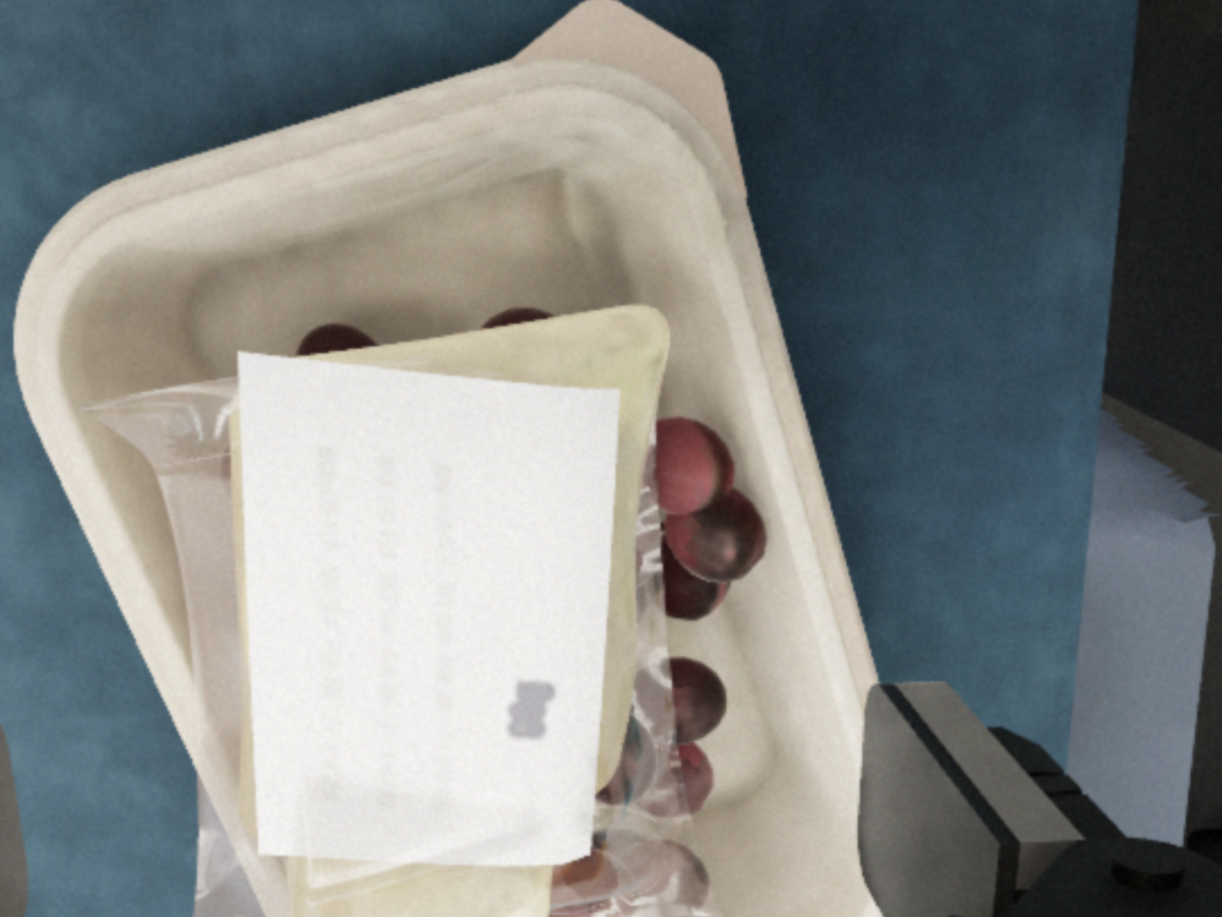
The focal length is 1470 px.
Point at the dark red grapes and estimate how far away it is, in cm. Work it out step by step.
Location: (698, 503)
Opposite edges: (665, 519), (759, 512)
Span in pixels = √((759 − 665)² + (519 − 512)²) = 94 px
Actual span ≈ 1.7 cm
Distance = focal length × actual span ÷ span in pixels = 1470 × 1.7 ÷ 94 = 26.6 cm
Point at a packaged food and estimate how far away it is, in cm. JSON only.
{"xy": [503, 789], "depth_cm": 23.3}
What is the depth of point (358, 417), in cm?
21.8
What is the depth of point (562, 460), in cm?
22.2
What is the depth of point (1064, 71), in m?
0.285
